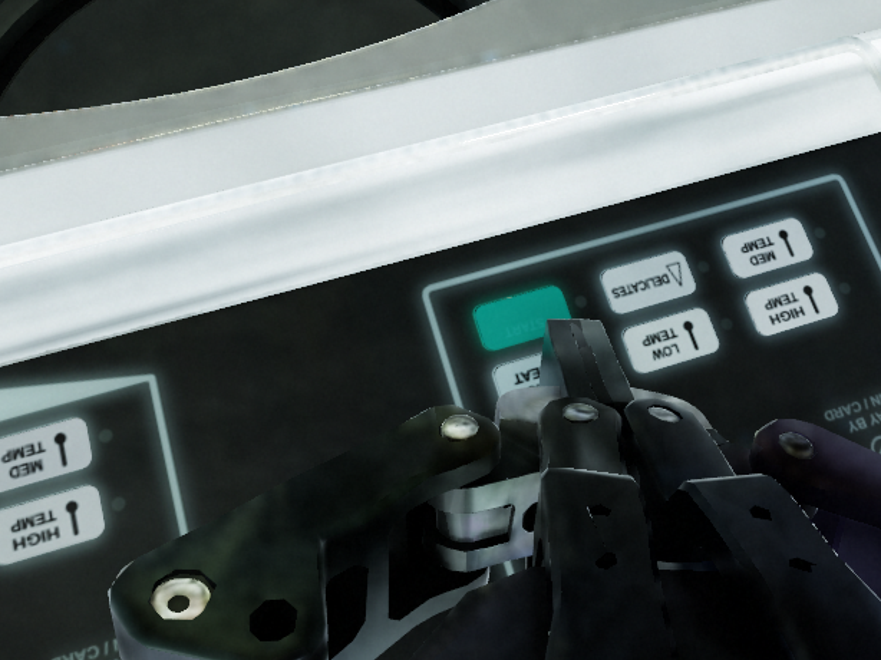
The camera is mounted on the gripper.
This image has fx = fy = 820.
Query: In this wrist-cam shot, is point [369, 395] on the left or the right side of the fingers?
Result: left
Query: In this wrist-cam shot, is point [811, 380] on the left or the right side of the fingers?
Result: right
Query: In the image seen by the wrist camera, must the arm shift upward or downward to aim at point [369, 395]?
Result: down
Query: What is the forward (approach-axis) distance from the jaw tips to point [369, 395]?
Result: approximately 17 millimeters
